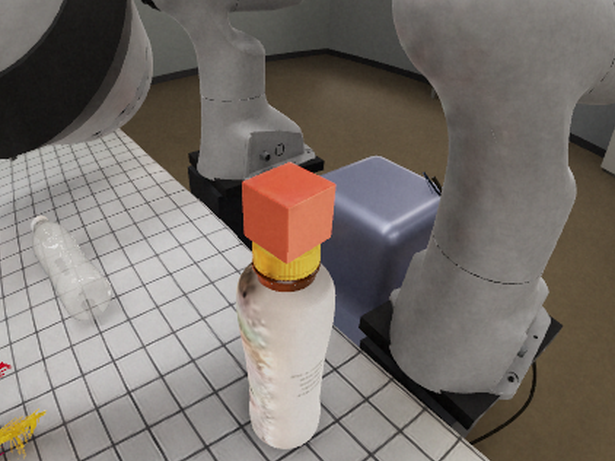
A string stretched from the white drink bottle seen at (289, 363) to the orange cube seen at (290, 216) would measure 4.2 inches.
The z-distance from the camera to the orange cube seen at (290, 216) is 7.7 inches.
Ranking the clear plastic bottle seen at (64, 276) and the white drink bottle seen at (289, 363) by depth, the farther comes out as the clear plastic bottle.
